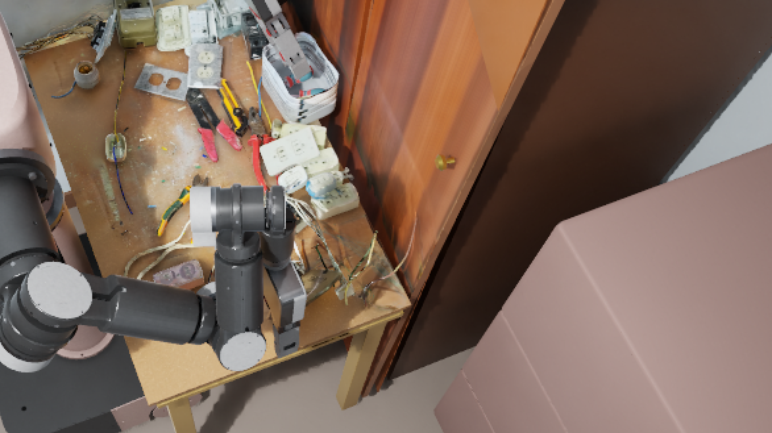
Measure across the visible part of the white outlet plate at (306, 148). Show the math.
Physical size: about 11.3 cm
Edges: (264, 162), (315, 140)
Size in the image = sqrt((315 - 264)^2 + (162 - 140)^2) = 56 px
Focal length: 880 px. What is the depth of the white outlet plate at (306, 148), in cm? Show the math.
Depth = focal length * physical size / size in the image = 880 * 11.3 / 56 = 177.6 cm
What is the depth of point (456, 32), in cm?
127.0
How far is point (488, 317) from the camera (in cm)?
227.8
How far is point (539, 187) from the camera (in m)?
1.605
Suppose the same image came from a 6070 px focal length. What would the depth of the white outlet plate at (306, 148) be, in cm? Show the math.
Depth = focal length * physical size / size in the image = 6070 * 11.3 / 56 = 1224.8 cm
